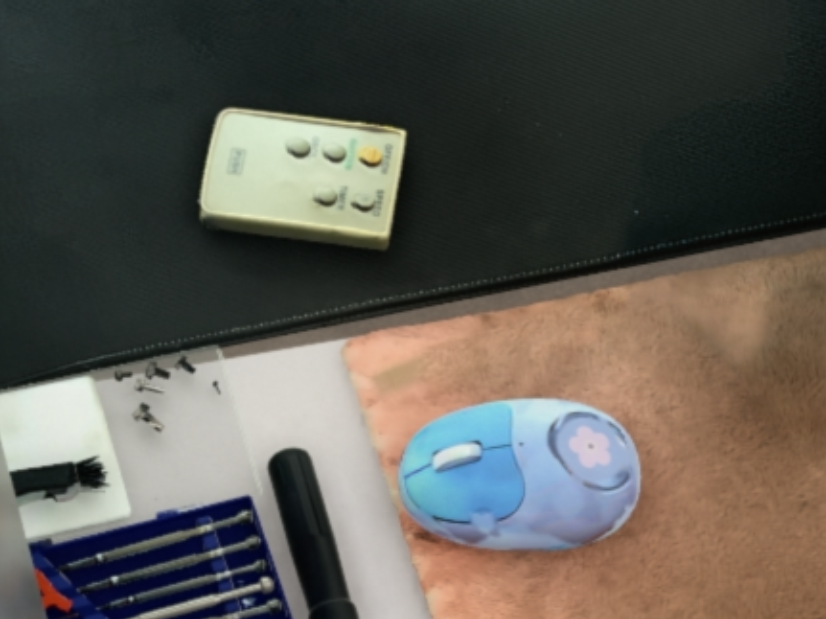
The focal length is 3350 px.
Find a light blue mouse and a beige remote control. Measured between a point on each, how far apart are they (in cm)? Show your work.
Light blue mouse: at (572, 455), depth: about 127.0 cm
Beige remote control: at (334, 192), depth: about 134.4 cm
Gap in the image plane: about 14.1 cm
Depth gap = 134.4 - 127.0 = 7.4 cm
Total distance = sqrt(gap in the image plane^2 + depth gap^2) = sqrt(14.1^2 + 7.4^2) = 15.9 cm
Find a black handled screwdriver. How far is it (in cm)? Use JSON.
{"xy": [322, 560], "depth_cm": 126.1}
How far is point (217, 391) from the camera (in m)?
1.311
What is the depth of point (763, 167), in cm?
138.6
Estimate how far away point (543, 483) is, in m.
1.265
